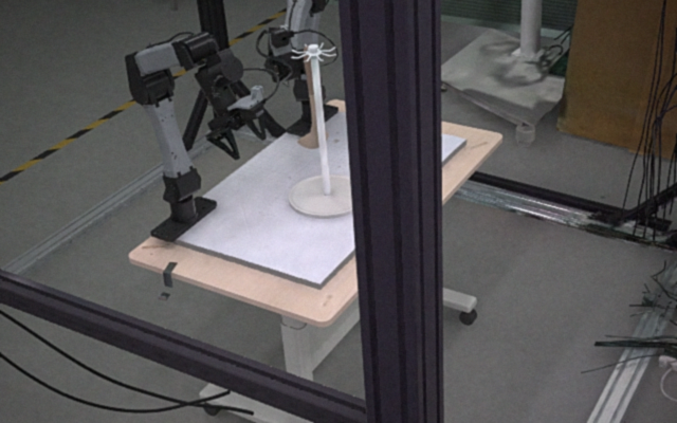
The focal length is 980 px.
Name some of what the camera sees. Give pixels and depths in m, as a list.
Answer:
- white hook stand (324, 190): 2.592 m

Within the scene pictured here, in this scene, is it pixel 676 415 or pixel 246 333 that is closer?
pixel 676 415

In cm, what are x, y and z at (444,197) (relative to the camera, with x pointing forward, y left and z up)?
(261.4, -28.3, 3.8)

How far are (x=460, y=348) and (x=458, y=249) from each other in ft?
1.795

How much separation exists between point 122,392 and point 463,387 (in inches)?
40.40

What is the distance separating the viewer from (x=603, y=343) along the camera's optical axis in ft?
9.583

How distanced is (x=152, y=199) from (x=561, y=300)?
66.19 inches

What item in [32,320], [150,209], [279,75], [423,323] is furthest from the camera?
[150,209]

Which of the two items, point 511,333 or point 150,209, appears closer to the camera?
point 511,333

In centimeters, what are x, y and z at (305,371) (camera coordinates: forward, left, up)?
(252.3, 8.6, -41.2)

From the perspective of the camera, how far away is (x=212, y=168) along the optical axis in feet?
13.531

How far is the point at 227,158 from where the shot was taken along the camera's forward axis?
419.5cm

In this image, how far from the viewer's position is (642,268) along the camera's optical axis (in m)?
3.326

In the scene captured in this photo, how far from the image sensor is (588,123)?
4067 mm

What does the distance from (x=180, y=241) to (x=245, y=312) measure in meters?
0.823

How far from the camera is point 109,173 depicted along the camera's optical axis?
414.5 centimetres

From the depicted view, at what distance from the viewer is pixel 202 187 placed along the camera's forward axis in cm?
399.3

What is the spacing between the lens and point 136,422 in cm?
285.2
